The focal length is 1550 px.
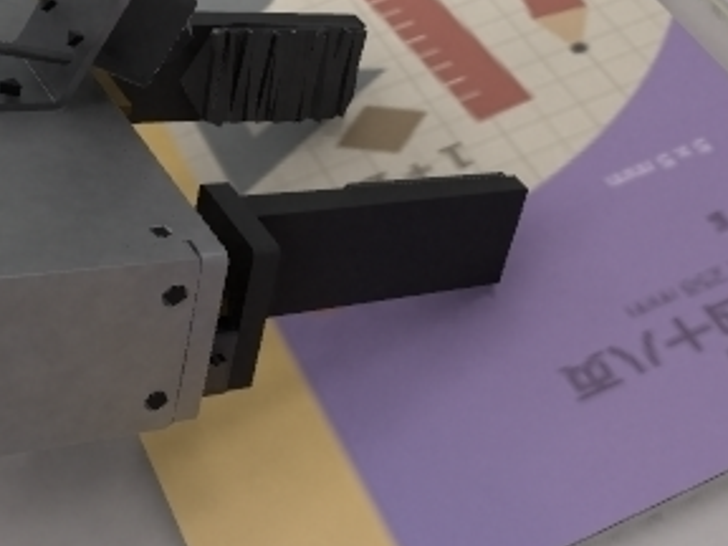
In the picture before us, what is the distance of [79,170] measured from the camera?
1.069 ft

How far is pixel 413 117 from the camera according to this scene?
1.479ft

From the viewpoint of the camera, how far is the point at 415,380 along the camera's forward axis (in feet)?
1.247

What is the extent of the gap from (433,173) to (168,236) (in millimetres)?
133

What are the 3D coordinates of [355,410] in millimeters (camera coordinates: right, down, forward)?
(-2, 33, 377)

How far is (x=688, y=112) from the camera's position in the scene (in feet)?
1.421

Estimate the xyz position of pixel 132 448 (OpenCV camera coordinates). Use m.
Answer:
(-0.056, 0.043, 0.386)

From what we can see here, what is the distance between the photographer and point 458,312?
0.394 meters

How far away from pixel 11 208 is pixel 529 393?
13.0 centimetres

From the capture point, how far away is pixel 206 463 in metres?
0.373

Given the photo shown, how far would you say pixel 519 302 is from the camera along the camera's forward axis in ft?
1.288

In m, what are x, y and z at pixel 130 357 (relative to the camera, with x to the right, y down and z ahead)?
(-0.046, 0.017, 0.315)

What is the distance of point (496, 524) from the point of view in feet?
1.133

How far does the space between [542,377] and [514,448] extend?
2.2 cm

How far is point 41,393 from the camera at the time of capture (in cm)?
31.0

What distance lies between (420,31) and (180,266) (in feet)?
0.635
